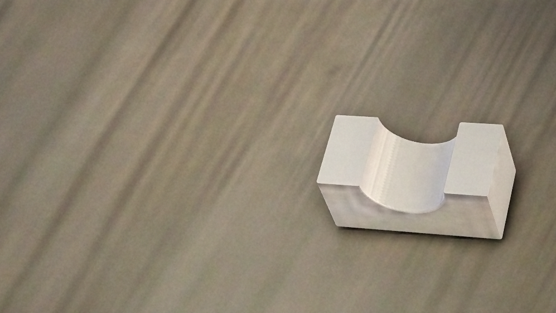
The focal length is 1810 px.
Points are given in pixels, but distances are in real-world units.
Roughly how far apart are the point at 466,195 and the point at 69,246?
0.531 feet

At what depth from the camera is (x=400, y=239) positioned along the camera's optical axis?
647 mm

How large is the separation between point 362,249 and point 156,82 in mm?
124

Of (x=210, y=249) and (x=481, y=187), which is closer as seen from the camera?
(x=481, y=187)

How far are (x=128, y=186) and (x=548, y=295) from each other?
0.565ft

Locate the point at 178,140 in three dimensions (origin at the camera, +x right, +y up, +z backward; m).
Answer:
(-0.039, 0.006, -0.701)

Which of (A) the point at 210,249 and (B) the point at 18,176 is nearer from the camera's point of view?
(A) the point at 210,249

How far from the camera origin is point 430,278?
2.080ft

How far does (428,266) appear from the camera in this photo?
2.090ft

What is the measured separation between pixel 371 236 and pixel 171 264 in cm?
7.6

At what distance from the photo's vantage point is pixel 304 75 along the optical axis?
70.2 cm

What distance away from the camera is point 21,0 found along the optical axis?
2.521 ft

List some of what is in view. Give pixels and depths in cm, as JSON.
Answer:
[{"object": "light wooden arch block", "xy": [403, 196], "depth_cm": 63.7}]

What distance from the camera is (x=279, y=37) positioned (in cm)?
71.7

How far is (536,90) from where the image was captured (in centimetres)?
66.7

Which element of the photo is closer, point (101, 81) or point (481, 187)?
point (481, 187)

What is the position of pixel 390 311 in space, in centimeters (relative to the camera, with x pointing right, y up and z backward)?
(3.9, -5.4, -63.1)

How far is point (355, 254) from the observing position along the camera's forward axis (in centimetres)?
64.9
